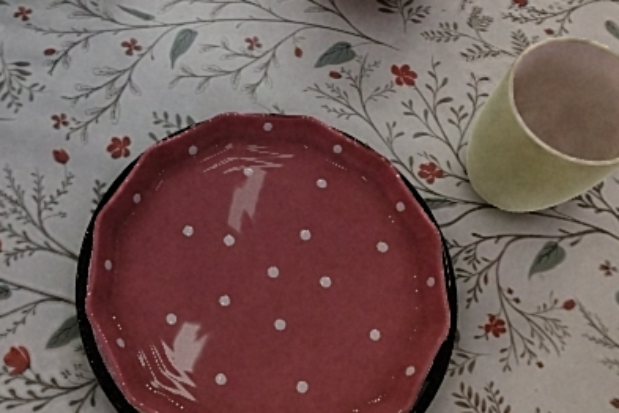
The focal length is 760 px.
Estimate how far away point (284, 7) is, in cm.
56.5
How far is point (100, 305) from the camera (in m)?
0.411
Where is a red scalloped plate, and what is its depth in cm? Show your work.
Pixel: (292, 295)
Endpoints: (88, 280), (446, 294)
Size in pixels = √((446 - 88)² + (294 - 280)²) = 358 px
True size ≈ 19.5 cm
Depth = focal length × true size / size in pixels = 760 × 19.5 / 358 = 41.4 cm
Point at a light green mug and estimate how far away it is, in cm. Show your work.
Pixel: (583, 90)
Endpoints: (561, 36), (561, 203)
Size in pixels = 203 - 36 = 167 px
True size ≈ 9.7 cm
Depth = focal length × true size / size in pixels = 760 × 9.7 / 167 = 44.1 cm
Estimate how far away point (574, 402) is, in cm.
45.5
